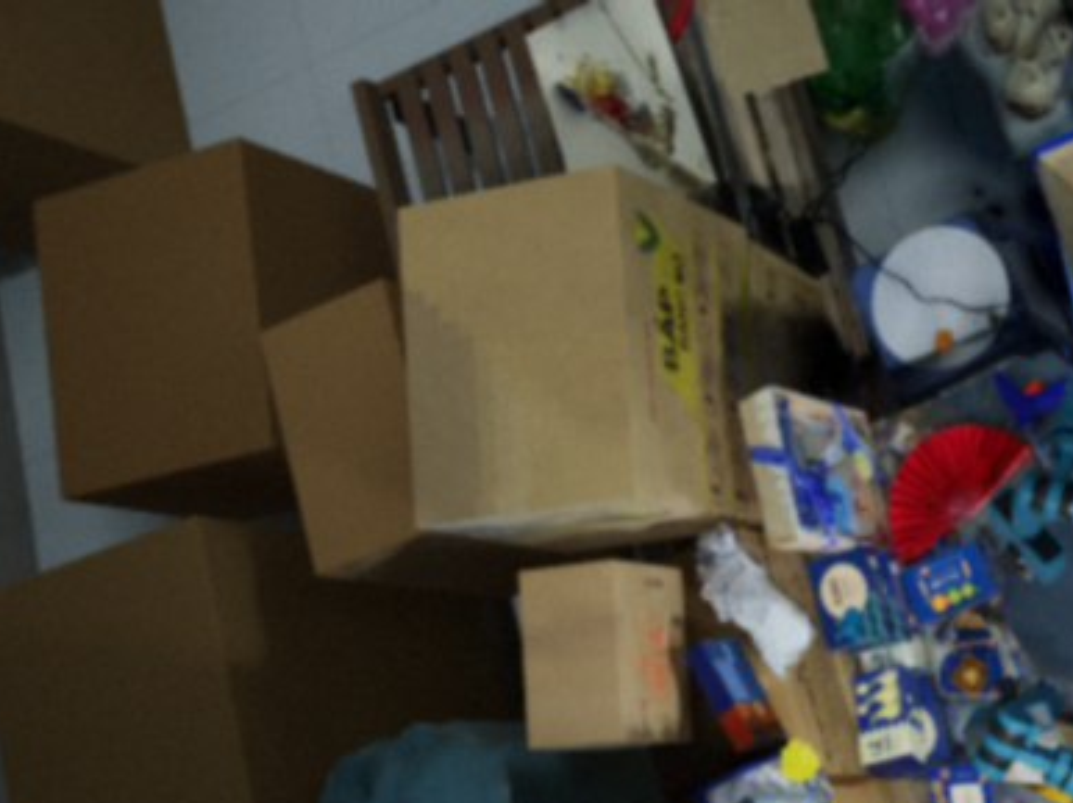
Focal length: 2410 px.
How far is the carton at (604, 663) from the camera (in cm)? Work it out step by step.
Real span ≈ 28.7 cm
Edge pixels: (598, 561), (610, 747)
Apparent span = √((610 − 598)² + (747 − 561)²) = 186 px
Depth = focal length × real span ÷ apparent span = 2410 × 28.7 ÷ 186 = 371.9 cm
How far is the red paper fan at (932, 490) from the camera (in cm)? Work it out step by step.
Real span ≈ 25.5 cm
Edge pixels: (889, 534), (996, 428)
Apparent span = √((996 − 889)² + (534 − 428)²) = 151 px
Depth = focal length × real span ÷ apparent span = 2410 × 25.5 ÷ 151 = 407.0 cm
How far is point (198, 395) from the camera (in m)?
4.76
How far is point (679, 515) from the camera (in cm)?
385.2
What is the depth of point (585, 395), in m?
3.67
